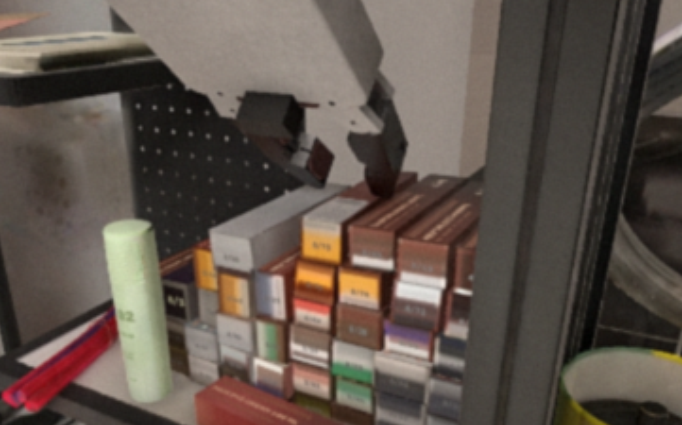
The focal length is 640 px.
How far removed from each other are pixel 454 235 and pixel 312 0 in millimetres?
218

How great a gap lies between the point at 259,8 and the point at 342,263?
0.766ft

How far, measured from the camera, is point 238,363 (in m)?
0.61

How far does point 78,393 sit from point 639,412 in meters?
0.54

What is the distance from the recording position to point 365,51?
0.42m

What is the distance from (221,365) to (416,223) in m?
0.26

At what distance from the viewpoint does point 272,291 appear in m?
0.57

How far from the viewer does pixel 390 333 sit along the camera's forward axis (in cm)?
52.2

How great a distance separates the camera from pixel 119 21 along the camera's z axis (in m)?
0.85

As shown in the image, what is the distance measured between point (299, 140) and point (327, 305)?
156mm

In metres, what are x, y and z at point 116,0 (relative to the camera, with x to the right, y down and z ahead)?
(-0.143, -0.132, 0.413)

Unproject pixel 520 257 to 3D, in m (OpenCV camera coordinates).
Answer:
(0.104, 0.028, 0.377)

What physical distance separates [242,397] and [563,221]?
0.35 meters

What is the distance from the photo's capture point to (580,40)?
328mm

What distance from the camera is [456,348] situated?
1.612ft

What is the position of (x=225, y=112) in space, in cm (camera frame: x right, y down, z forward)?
(-9.5, -7.9, 52.5)

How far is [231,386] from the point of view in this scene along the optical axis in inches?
23.51

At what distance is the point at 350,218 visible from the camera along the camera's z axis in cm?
53.9
